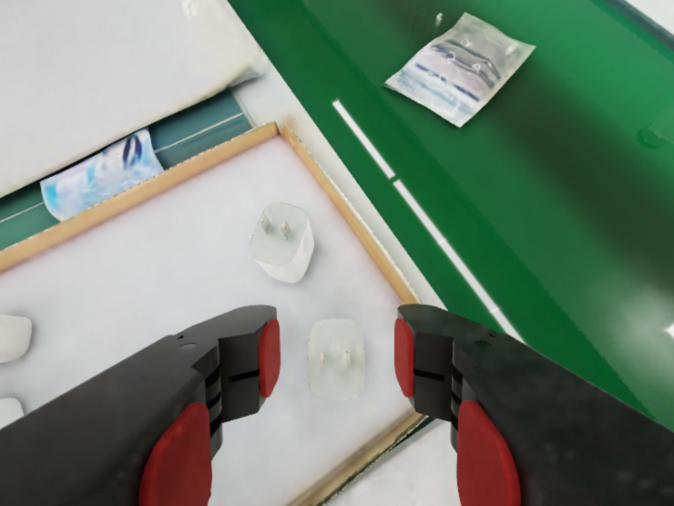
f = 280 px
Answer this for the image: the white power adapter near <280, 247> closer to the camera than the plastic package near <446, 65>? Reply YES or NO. YES.
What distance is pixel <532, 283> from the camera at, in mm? 234 mm.
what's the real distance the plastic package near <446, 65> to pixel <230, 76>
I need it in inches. 8.8 in.
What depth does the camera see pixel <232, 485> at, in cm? 16.9 cm.
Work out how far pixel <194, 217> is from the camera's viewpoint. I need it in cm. 22.8 cm.
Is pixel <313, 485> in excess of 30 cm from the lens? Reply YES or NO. NO.
